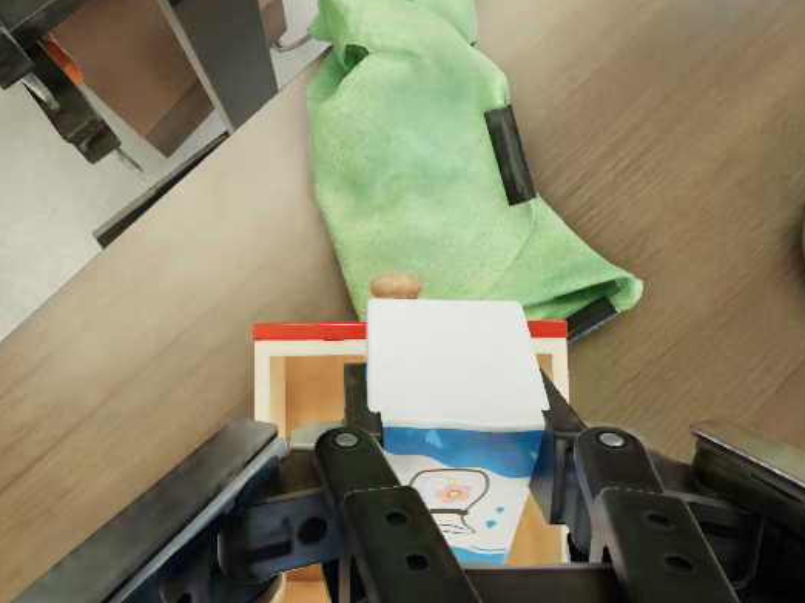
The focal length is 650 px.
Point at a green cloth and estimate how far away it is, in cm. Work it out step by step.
Position in the image: (414, 181)
Edges: (327, 227), (516, 123)
Apparent span = √((516 − 327)² + (227 − 123)²) = 216 px
Physical span ≈ 10.7 cm
Depth = focal length × physical span / apparent span = 650 × 10.7 / 216 = 32.2 cm
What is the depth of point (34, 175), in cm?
108.2
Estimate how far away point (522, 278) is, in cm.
32.7
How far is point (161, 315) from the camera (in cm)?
33.3
